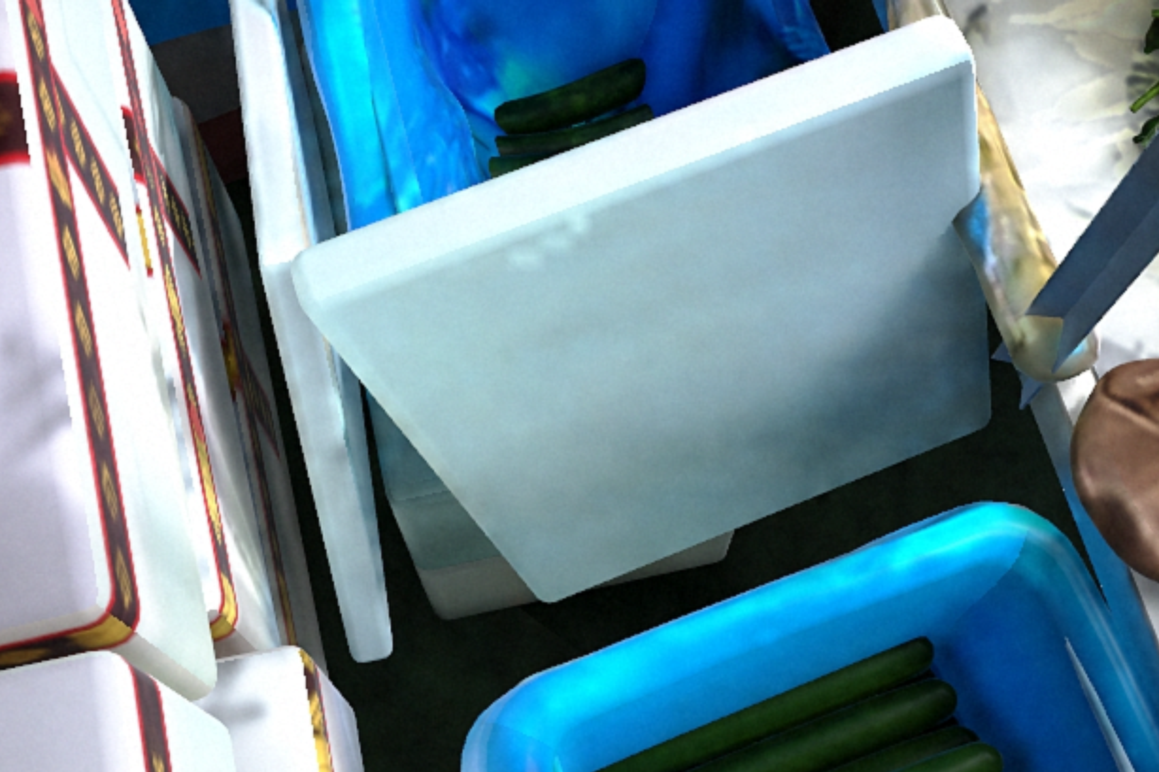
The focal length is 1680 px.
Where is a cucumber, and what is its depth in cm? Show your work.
Position in the image: (561, 104)
Endpoints: (500, 127), (645, 77)
Span in pixels = √((645 − 500)² + (127 − 77)²) = 153 px
Real span ≈ 12.1 cm
Distance from the camera = focal length × real span ÷ span in pixels = 1680 × 12.1 ÷ 153 = 132.9 cm
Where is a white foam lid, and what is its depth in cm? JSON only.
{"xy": [757, 308], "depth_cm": 99.6}
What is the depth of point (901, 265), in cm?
100.4
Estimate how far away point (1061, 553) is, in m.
0.935
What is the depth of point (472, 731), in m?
0.965
